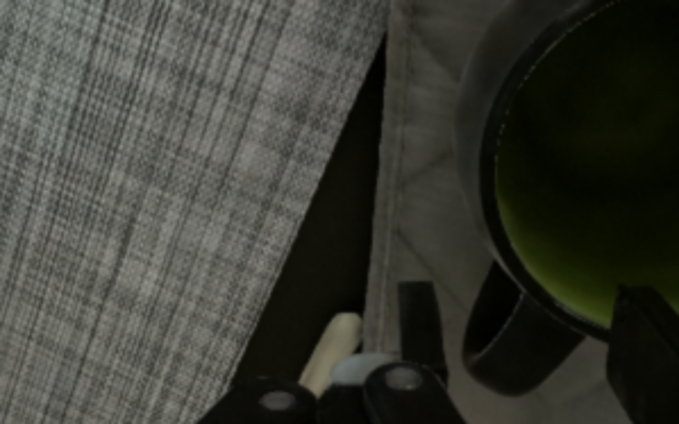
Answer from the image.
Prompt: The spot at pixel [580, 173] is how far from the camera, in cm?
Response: 28.3 centimetres

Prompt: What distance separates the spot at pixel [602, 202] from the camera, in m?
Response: 0.282 metres

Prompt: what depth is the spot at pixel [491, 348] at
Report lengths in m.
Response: 0.221 metres

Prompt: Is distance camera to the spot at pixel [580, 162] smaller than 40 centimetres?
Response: Yes

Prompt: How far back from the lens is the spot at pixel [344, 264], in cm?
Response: 32.7 centimetres

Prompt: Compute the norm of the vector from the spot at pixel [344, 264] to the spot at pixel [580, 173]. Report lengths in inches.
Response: 3.9 inches

